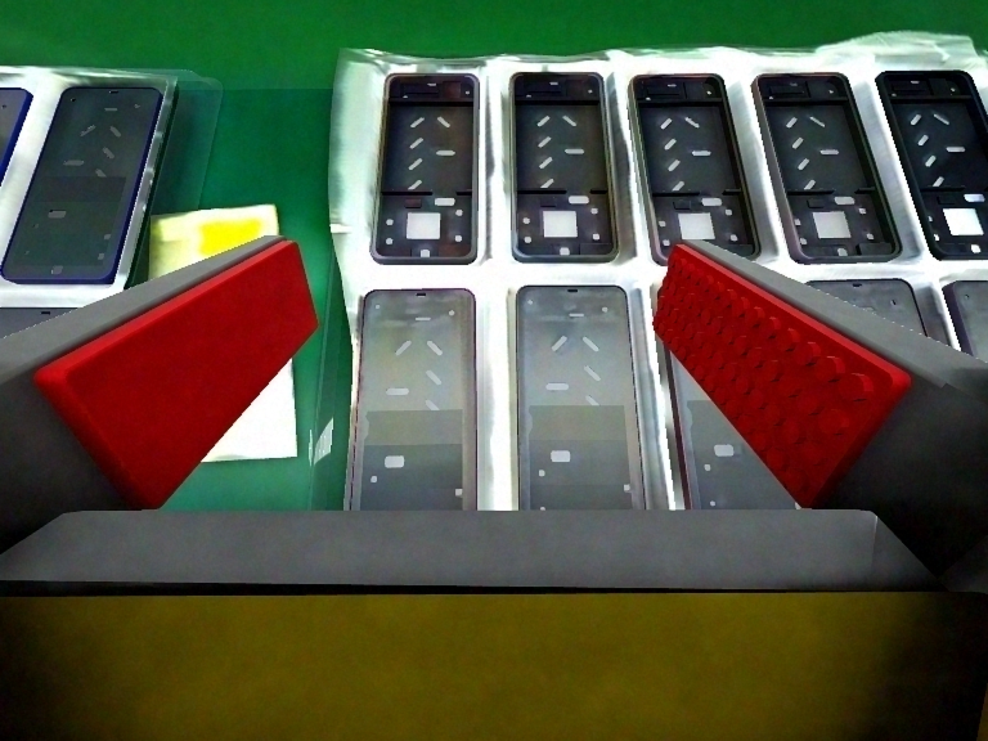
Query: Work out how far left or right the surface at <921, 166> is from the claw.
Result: 327 mm to the right
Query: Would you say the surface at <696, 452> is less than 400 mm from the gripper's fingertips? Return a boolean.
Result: True
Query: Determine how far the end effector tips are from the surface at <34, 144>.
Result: 399 mm
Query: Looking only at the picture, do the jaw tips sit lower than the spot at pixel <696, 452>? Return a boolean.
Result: False
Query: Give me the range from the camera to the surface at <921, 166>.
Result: 285 mm
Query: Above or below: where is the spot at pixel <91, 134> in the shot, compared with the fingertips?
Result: Above
